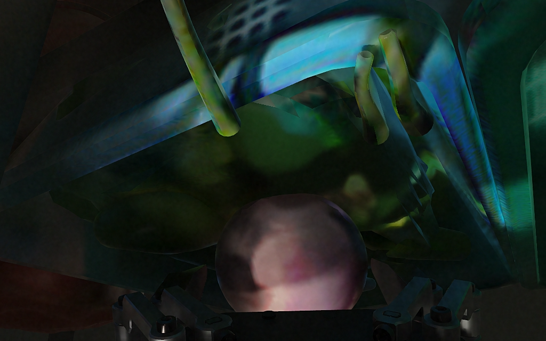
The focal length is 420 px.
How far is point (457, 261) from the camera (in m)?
0.38
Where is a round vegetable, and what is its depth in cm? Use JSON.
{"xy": [302, 274], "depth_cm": 17.7}
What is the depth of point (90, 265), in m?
0.28
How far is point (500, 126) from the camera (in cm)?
13.1
